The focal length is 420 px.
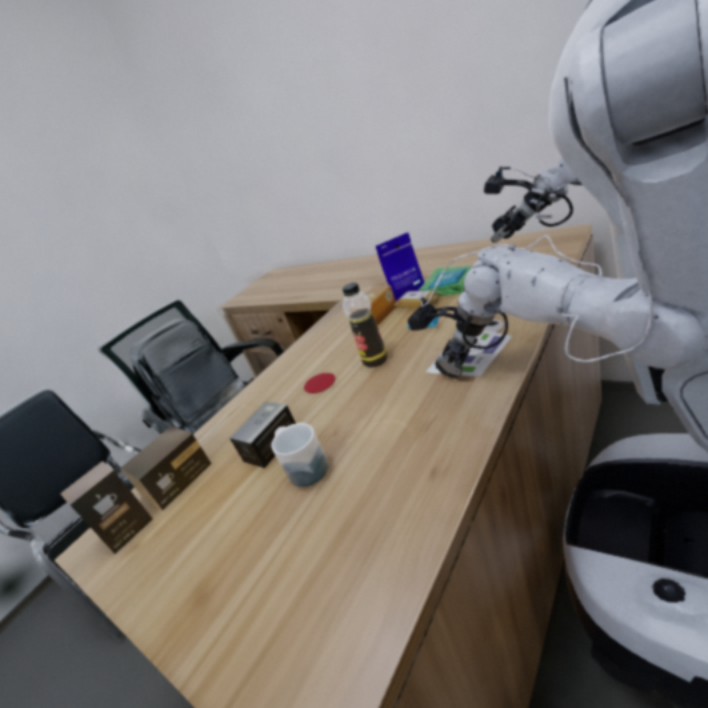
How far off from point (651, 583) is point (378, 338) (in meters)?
0.745

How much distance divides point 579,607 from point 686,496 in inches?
15.40

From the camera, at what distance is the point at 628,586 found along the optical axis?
2.950 feet

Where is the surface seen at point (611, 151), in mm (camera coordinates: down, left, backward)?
(-199, -245, -446)

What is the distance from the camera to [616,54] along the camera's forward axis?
401 mm

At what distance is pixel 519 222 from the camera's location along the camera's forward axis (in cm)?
109.0

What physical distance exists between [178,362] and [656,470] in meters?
1.627

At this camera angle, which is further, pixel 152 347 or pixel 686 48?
pixel 152 347

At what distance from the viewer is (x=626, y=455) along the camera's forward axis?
3.838 ft

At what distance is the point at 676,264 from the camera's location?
0.487m

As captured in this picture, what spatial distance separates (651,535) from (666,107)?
1.057m

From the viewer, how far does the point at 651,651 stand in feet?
2.777

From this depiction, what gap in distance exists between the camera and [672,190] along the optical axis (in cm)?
44.6

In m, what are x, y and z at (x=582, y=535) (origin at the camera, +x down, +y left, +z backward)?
(0.464, -0.561, -1.133)

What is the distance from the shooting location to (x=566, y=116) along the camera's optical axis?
582 mm

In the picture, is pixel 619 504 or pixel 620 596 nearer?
pixel 620 596

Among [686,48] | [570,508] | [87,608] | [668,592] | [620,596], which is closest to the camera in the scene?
[686,48]
